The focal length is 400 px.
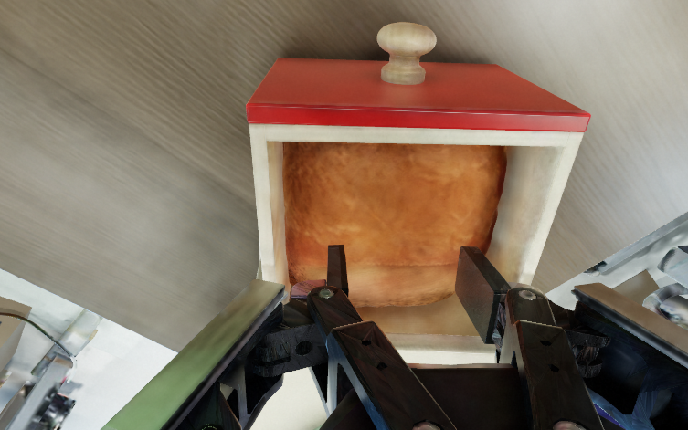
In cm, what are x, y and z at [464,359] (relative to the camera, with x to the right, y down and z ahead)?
(5.3, 6.3, 17.6)

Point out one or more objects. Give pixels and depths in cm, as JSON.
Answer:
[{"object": "wooden box", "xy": [535, 181], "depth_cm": 15.8}]

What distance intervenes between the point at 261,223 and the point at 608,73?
0.655ft

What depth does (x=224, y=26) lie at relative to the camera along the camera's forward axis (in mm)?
197

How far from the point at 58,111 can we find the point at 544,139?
241 mm

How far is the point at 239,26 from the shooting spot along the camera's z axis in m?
0.20

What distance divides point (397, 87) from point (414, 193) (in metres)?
0.04

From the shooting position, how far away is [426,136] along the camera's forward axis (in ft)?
0.45

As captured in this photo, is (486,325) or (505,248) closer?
(486,325)

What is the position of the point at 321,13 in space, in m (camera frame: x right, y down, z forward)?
(-0.011, -0.098, 0.195)

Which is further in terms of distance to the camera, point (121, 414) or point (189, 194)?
point (189, 194)

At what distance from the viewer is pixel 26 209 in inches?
10.08

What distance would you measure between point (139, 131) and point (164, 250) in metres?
0.09

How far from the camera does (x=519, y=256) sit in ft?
0.56

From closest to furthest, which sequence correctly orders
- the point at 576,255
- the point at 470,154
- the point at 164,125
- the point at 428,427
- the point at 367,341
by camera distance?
1. the point at 428,427
2. the point at 367,341
3. the point at 470,154
4. the point at 164,125
5. the point at 576,255

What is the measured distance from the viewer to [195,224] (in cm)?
26.6

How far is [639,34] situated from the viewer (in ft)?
0.67

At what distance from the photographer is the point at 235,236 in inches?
10.73
